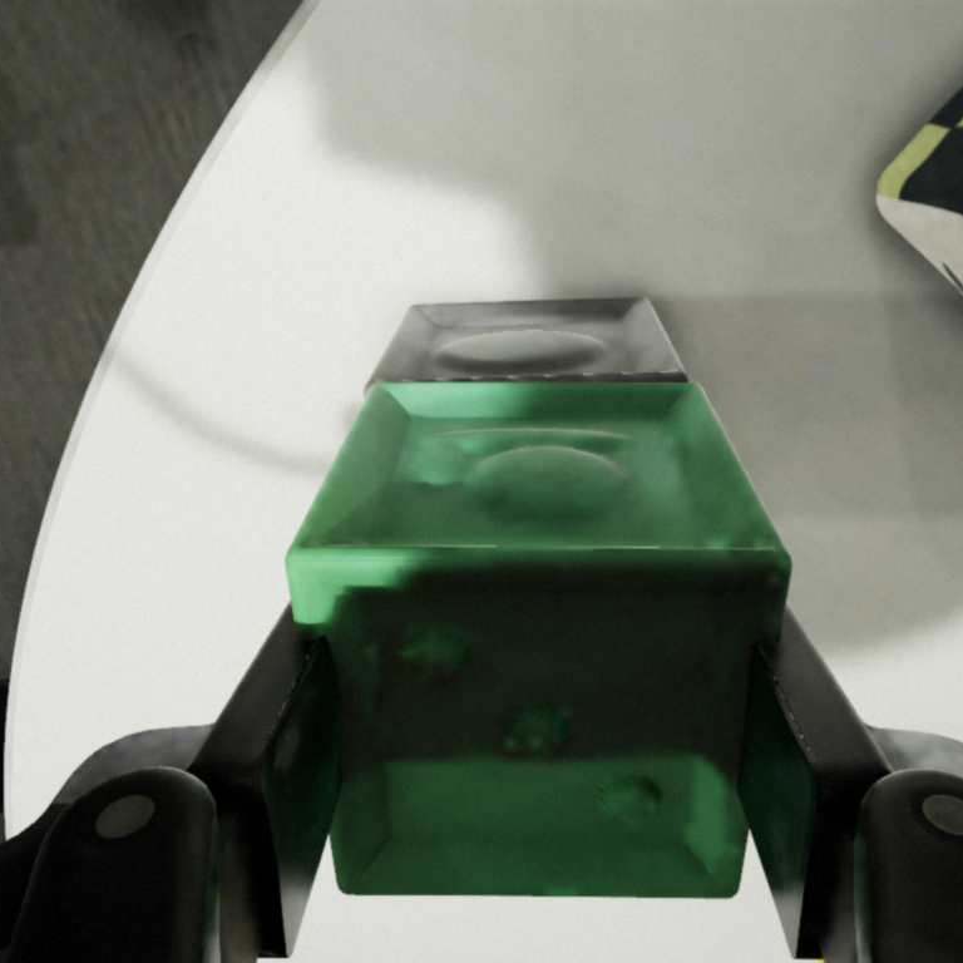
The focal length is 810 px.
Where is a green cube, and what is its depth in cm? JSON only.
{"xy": [479, 757], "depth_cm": 10.2}
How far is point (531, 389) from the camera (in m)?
0.129
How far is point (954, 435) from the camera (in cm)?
19.7
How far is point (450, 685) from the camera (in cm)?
9.6
